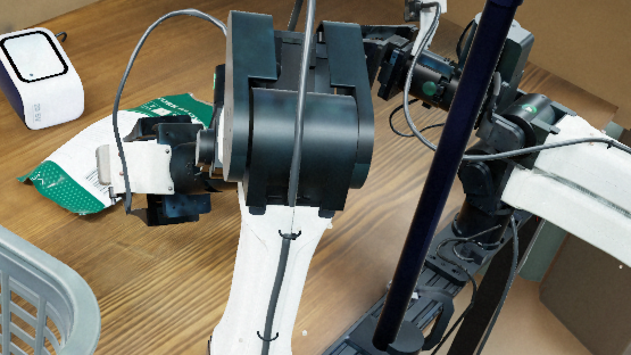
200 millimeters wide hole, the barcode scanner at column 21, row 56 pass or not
yes

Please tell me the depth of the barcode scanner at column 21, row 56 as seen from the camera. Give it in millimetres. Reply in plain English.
Roughly 1181 millimeters.

